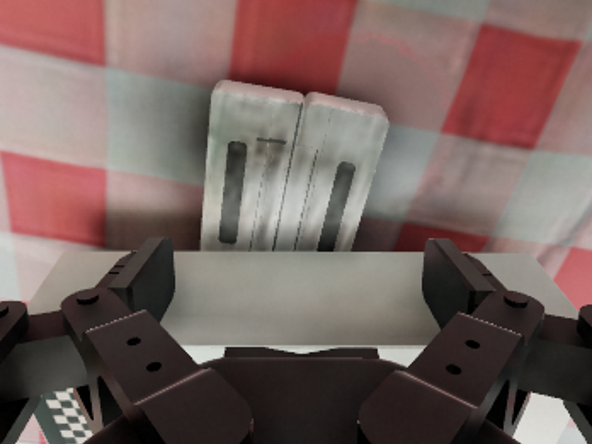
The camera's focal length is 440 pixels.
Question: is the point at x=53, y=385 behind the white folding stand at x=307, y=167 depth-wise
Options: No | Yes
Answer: No

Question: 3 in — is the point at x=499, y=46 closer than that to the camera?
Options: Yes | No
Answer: No

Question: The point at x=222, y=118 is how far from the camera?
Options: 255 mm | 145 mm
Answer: 145 mm

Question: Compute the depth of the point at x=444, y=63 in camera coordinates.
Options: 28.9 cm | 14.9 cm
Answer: 14.9 cm

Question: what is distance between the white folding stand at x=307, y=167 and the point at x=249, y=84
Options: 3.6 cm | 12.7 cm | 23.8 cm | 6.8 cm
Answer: 3.6 cm

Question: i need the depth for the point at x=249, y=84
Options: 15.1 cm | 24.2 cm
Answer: 15.1 cm

